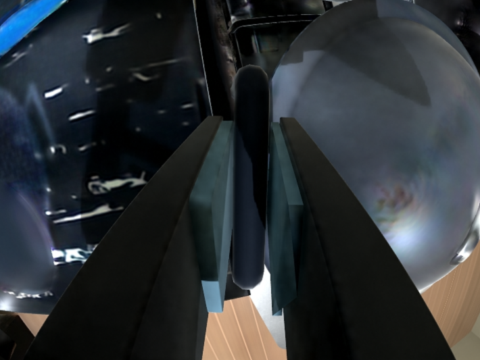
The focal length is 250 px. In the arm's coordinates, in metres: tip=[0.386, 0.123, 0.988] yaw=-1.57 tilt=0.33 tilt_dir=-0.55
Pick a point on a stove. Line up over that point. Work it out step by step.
Stove: at (229, 24)
Spot straight below the gripper: (212, 124)
Error right in the image ~ 0.007 m
Error up in the image ~ 0.117 m
Image right, in the arm's axes = (cos(yaw), sin(yaw)) = (cos(-1.57), sin(-1.57)) = (0.001, -1.000)
Image up, in the arm's axes = (-sin(yaw), cos(yaw)) = (1.000, 0.001)
Move = error right * image right + error up * image up = 0.007 * (0.001, -1.000) + 0.117 * (1.000, 0.001) = (0.117, -0.007) m
Goal = tip + move = (0.386, 0.123) + (0.117, -0.007) = (0.503, 0.116) m
Length of the move = sqrt(0.117**2 + (-0.007)**2) = 0.117 m
Lined up before moving (within 0.02 m)? 0.117 >= 0.02, so no
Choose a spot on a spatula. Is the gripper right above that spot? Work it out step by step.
Spatula: at (26, 13)
Spot straight below the gripper: (212, 124)
Error right in the image ~ -0.199 m
Error up in the image ~ 0.129 m
Image right, in the arm's axes = (cos(yaw), sin(yaw)) = (cos(-1.57), sin(-1.57)) = (0.001, -1.000)
Image up, in the arm's axes = (-sin(yaw), cos(yaw)) = (1.000, 0.001)
Move = error right * image right + error up * image up = -0.199 * (0.001, -1.000) + 0.129 * (1.000, 0.001) = (0.129, 0.199) m
Goal = tip + move = (0.386, 0.123) + (0.129, 0.199) = (0.515, 0.322) m
Length of the move = sqrt(0.129**2 + 0.199**2) = 0.237 m
Lined up (within 0.02 m)? 0.237 >= 0.02, so no
